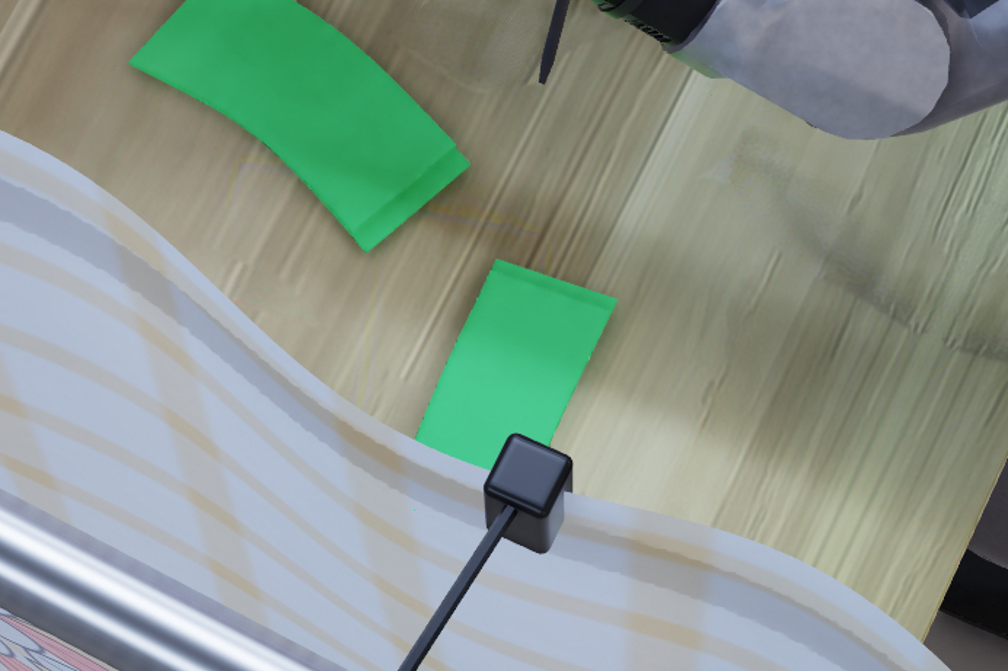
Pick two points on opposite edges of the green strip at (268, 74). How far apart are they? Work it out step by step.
Real size ≈ 13.9 cm
Edge pixels: (182, 5), (427, 202)
Size in pixels = √((427 - 182)² + (202 - 5)²) = 314 px
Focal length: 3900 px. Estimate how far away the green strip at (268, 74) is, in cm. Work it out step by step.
Depth = focal length × real size / size in pixels = 3900 × 13.9 / 314 = 172.6 cm
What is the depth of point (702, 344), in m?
1.619
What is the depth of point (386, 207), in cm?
164.0
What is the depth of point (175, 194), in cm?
164.7
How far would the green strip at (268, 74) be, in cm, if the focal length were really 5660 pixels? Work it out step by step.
Depth = focal length × real size / size in pixels = 5660 × 13.9 / 314 = 250.6 cm
